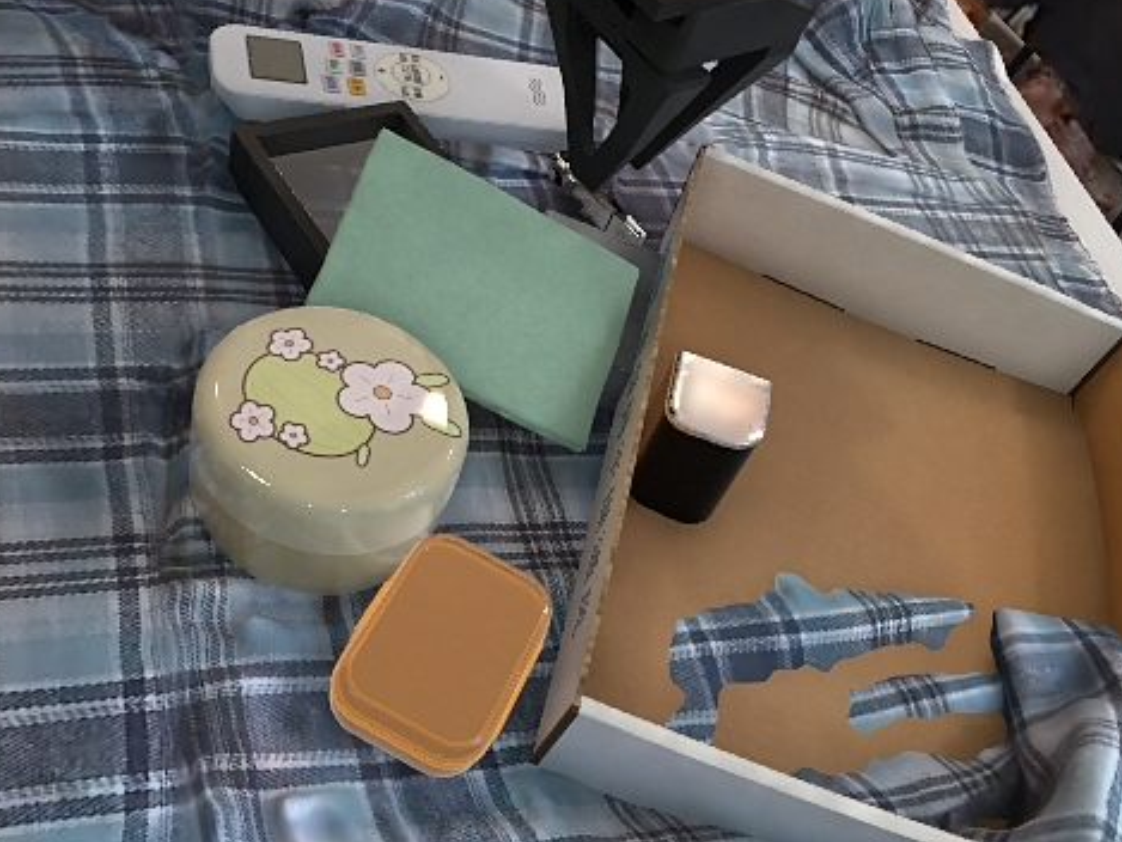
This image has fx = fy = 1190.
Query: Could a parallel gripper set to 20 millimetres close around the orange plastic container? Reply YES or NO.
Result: NO
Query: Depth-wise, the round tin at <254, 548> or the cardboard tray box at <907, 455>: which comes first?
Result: Closer: the round tin
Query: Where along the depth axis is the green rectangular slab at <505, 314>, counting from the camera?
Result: Approximately 377 millimetres.
